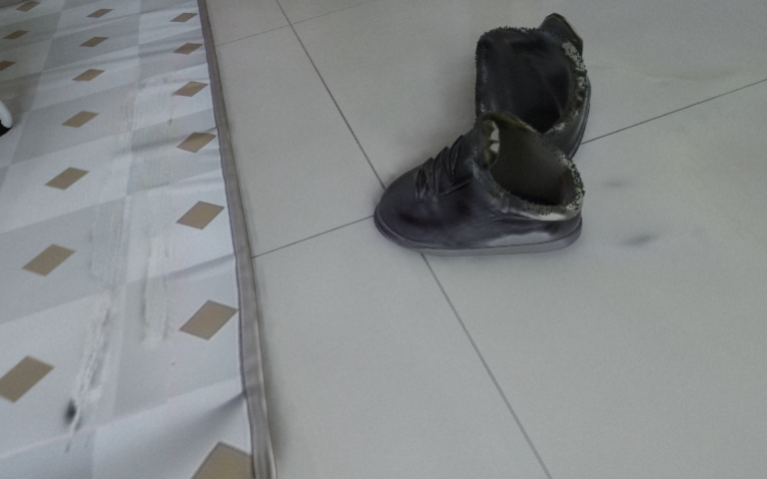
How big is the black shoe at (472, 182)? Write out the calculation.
Physical size ≈ 19.8 cm
Endpoints: (392, 182), (584, 182)
Size in pixels = 584 - 392 = 192 px
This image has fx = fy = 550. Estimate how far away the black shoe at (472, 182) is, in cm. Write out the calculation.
Depth = focal length * physical size / size in pixels = 550 * 19.8 / 192 = 56.7 cm
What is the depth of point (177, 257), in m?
0.621
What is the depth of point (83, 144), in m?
0.837
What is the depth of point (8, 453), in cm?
46.6
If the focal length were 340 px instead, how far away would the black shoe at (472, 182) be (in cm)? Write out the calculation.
Depth = focal length * physical size / size in pixels = 340 * 19.8 / 192 = 35.1 cm
